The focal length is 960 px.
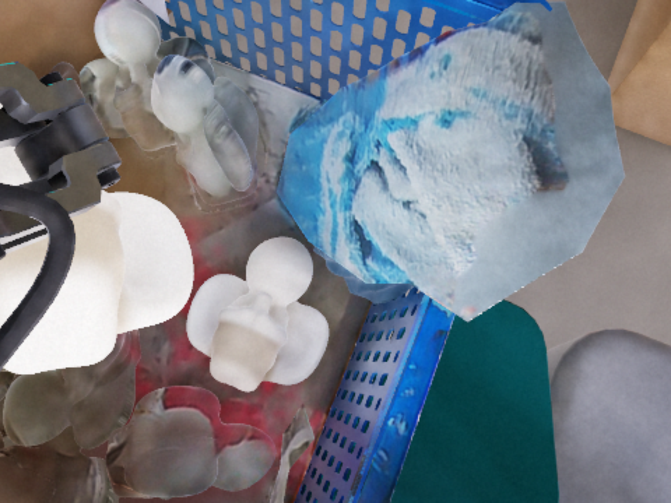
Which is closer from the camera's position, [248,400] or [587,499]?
[248,400]

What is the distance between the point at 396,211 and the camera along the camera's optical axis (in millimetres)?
517

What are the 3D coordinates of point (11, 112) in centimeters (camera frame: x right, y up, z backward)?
(-7.2, 3.1, -21.6)

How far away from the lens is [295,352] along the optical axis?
68.7 centimetres

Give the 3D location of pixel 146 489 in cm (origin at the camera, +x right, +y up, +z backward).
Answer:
(-12.0, -15.0, -60.7)

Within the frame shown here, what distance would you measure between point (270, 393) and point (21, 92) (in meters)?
0.497

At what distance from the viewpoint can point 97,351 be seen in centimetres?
28.6

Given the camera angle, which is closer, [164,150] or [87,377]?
[87,377]

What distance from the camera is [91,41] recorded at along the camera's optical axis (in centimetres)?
70.5

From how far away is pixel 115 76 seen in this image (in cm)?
71.3

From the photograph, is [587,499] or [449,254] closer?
[449,254]

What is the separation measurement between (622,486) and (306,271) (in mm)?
375

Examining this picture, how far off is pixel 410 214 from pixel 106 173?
0.297m

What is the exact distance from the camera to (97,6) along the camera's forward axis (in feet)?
2.284

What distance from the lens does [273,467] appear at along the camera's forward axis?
681 millimetres

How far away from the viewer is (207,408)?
0.667 meters

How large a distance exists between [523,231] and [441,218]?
0.168 ft

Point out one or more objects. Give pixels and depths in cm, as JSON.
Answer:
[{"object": "thin pointed scrap", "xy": [304, 432], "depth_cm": 68.4}]
